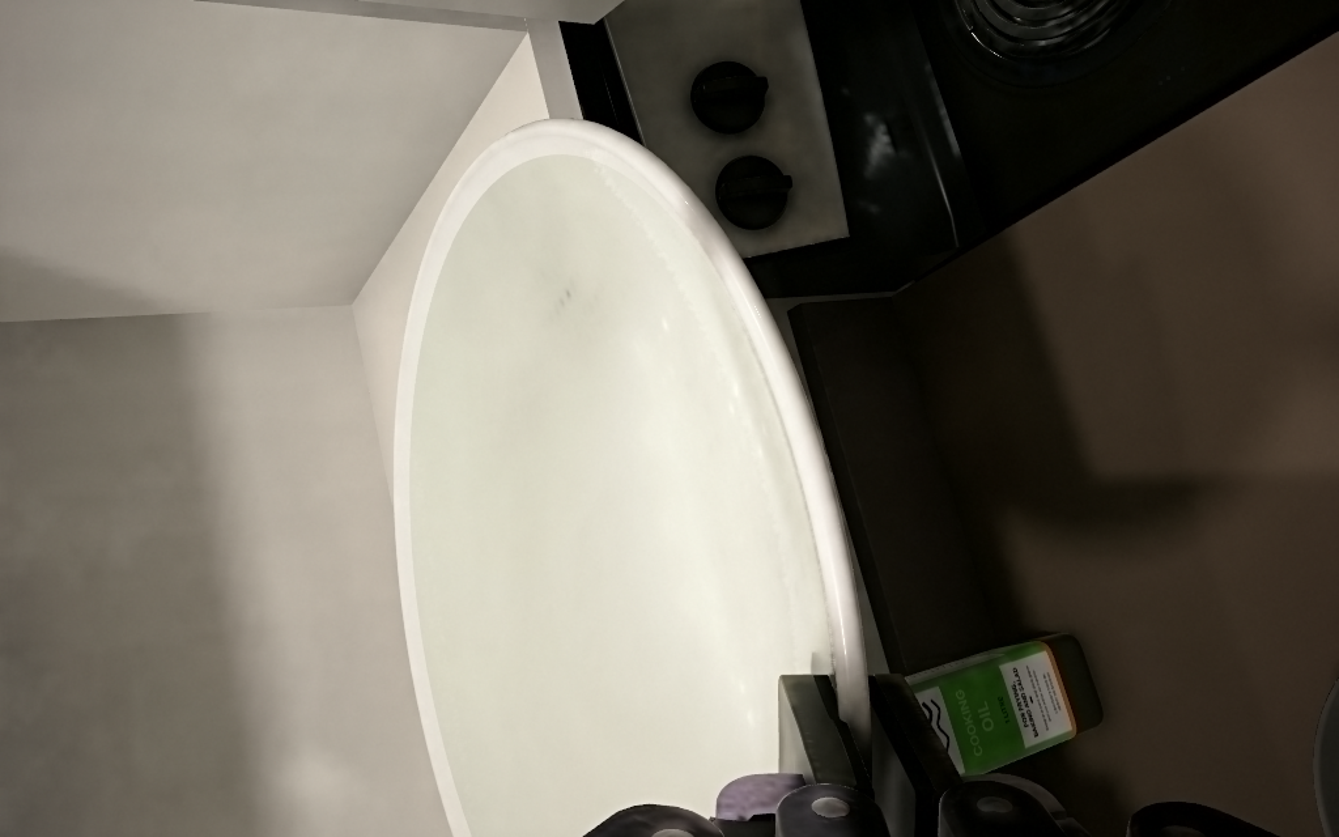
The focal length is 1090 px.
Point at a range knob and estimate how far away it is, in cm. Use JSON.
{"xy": [726, 98], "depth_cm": 77.8}
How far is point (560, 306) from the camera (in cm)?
24.8
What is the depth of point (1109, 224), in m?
0.77
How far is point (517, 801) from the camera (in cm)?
28.4
